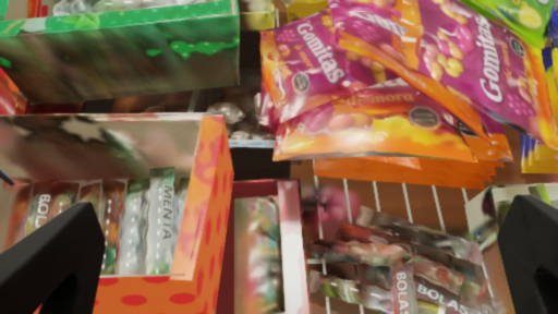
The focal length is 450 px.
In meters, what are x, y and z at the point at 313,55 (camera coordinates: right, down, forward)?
(0.024, -0.072, 0.320)

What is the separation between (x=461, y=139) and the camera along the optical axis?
282mm

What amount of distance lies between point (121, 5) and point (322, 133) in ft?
0.71

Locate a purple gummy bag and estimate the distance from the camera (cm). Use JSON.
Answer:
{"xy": [495, 88], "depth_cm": 30.3}

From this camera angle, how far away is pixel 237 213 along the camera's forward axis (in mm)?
340

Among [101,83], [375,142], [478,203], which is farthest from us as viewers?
[478,203]

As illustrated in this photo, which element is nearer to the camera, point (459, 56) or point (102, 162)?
point (459, 56)

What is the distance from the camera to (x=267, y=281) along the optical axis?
1.018ft

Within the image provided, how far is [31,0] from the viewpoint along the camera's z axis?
0.38 metres

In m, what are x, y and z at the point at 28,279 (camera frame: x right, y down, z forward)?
(-0.040, 0.020, 0.073)

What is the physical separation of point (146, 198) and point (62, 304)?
0.24 meters

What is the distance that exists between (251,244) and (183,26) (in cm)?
15.9

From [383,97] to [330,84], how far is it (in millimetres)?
36

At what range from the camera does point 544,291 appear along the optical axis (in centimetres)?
8.6

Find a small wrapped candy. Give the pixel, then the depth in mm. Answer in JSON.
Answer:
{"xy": [344, 288], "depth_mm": 339}

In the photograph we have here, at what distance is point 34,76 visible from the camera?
33.2cm

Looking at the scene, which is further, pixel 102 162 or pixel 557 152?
pixel 557 152

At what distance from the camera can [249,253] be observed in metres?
0.32

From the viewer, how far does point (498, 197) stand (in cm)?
37.6

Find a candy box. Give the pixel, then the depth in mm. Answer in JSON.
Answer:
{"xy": [79, 48], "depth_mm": 313}
